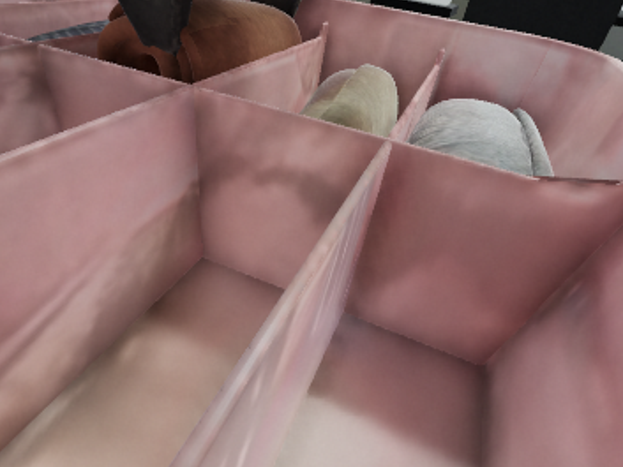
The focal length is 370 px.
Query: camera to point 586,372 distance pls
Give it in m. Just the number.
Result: 0.077
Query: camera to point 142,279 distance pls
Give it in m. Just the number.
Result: 0.116
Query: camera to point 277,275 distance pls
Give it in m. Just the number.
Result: 0.138
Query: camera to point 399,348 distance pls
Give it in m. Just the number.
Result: 0.126
